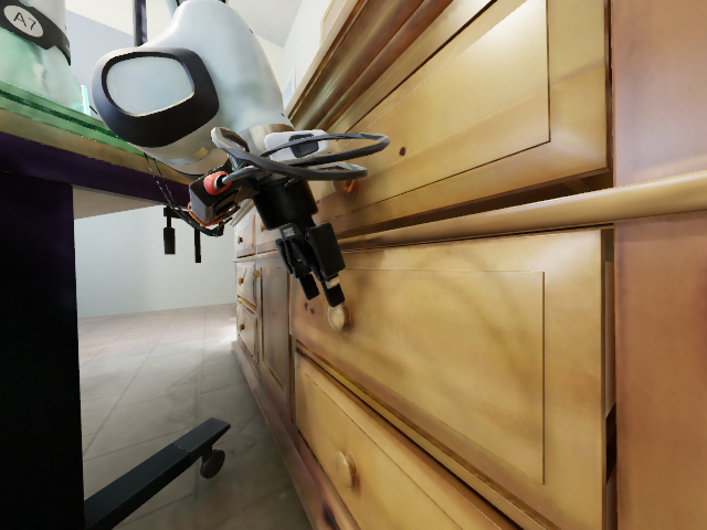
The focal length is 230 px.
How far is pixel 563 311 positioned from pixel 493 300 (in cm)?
4.0

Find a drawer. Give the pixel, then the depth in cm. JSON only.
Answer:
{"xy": [251, 330], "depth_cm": 100.7}

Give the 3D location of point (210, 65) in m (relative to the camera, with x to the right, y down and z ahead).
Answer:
(-0.142, -0.199, 0.230)

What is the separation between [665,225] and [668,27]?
101mm

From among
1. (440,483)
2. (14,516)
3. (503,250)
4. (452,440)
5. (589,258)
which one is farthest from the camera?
(14,516)

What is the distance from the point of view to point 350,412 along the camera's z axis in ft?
1.180

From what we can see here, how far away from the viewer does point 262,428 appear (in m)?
0.783

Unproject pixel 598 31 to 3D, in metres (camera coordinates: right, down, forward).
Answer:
(0.147, -0.140, 0.139)

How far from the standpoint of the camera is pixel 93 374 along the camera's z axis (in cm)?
120.6

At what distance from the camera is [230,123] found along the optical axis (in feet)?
0.806

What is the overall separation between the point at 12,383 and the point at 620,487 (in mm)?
655

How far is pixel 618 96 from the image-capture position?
0.132 metres

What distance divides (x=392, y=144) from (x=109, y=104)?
273 millimetres

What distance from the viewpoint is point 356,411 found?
13.77 inches

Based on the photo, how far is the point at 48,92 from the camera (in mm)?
355

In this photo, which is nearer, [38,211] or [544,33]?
[544,33]

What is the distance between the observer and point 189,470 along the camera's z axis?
627 mm

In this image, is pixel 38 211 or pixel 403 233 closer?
pixel 403 233
